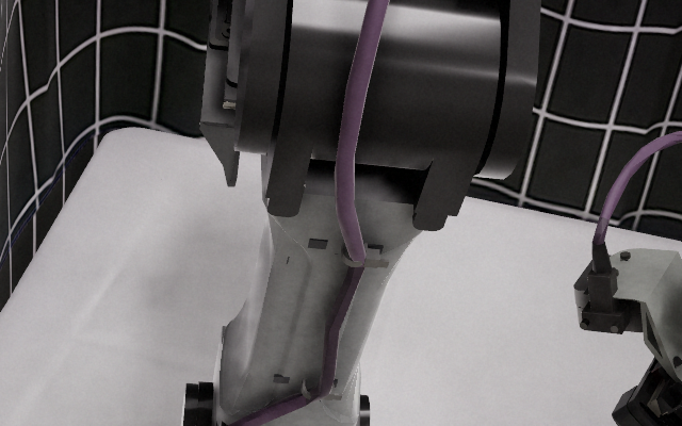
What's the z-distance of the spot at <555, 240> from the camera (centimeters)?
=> 109.5 cm
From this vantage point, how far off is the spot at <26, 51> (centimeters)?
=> 100.2 cm
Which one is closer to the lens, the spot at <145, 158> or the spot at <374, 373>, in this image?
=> the spot at <374, 373>
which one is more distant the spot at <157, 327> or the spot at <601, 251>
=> the spot at <157, 327>
